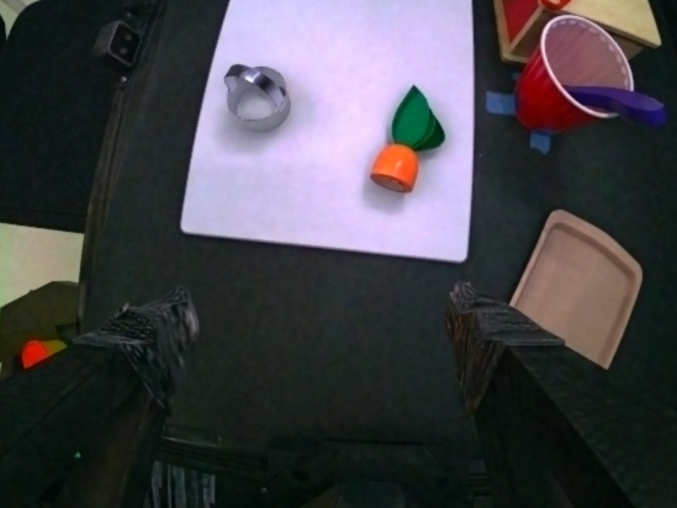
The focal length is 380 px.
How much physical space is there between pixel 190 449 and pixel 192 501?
74 mm

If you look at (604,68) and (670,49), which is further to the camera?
(670,49)

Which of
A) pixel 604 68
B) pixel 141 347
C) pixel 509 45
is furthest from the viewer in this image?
pixel 509 45

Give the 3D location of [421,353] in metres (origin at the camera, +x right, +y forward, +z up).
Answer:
(0.078, 0.350, -0.094)

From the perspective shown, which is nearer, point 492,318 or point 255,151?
point 492,318

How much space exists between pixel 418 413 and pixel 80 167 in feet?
1.918

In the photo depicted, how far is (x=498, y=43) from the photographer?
35.9 centimetres

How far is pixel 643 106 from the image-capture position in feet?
0.664

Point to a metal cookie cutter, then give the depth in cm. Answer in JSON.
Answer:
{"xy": [234, 94], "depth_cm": 33.6}

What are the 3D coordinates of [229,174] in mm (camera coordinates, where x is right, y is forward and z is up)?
(-104, 353, 76)

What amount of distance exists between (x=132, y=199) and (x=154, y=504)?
35.0 cm

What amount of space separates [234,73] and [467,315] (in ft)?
0.932

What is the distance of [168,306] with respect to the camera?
7.7cm

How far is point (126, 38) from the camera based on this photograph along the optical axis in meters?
0.335

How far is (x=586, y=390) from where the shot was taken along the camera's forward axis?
0.044 m

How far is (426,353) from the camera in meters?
0.350

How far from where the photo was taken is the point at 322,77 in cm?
35.4

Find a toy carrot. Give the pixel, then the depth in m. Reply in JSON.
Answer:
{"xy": [417, 122], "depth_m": 0.325}

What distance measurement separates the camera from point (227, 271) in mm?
355
